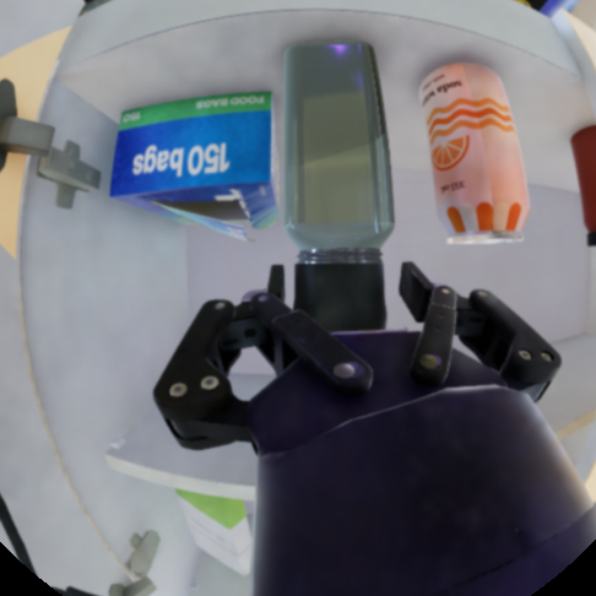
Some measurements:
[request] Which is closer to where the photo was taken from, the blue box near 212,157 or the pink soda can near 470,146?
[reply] the pink soda can
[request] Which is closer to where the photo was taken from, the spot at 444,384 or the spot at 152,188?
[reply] the spot at 444,384
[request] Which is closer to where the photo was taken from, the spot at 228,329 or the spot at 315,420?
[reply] the spot at 315,420
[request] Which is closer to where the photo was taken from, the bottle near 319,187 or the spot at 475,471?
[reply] the spot at 475,471
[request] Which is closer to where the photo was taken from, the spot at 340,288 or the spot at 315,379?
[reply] the spot at 315,379
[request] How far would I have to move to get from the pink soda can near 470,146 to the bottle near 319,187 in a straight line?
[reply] 9.3 cm
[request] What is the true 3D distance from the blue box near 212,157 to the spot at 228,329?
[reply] 13.3 cm
